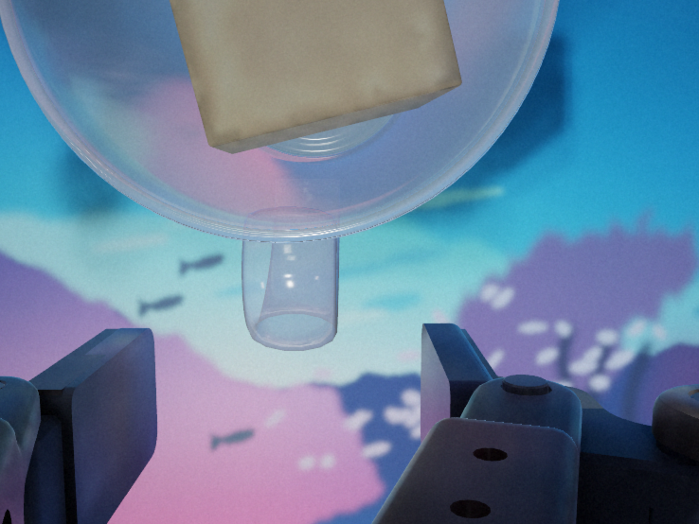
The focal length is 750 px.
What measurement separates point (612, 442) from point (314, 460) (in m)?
0.198

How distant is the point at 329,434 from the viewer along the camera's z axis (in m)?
0.265

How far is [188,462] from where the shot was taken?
26.6 centimetres

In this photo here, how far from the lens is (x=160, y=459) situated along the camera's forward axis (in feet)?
0.873

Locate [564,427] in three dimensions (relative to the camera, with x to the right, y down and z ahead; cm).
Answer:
(2.0, 1.6, 7.1)

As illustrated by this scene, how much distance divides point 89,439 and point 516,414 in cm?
5.5

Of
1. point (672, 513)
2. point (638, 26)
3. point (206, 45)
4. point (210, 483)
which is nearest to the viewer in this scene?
point (672, 513)

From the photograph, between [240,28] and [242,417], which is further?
[242,417]

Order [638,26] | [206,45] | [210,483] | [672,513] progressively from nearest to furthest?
1. [672,513]
2. [206,45]
3. [638,26]
4. [210,483]

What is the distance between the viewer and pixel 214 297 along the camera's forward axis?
10.15 inches

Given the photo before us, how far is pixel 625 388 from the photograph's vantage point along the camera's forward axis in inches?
10.35

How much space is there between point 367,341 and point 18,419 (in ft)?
0.626

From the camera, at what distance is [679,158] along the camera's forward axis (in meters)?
0.252

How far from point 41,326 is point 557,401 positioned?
0.221m

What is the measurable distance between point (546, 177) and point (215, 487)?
0.518ft

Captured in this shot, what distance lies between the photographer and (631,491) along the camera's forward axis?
2.94 inches

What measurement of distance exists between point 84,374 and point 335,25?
81mm

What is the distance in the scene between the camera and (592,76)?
0.248 meters

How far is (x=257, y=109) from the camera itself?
143 mm

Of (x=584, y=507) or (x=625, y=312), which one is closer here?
(x=584, y=507)

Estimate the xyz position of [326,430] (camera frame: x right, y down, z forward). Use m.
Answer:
(-0.008, 0.059, 0.265)

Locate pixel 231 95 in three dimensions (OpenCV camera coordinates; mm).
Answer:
(-22, -31, 142)
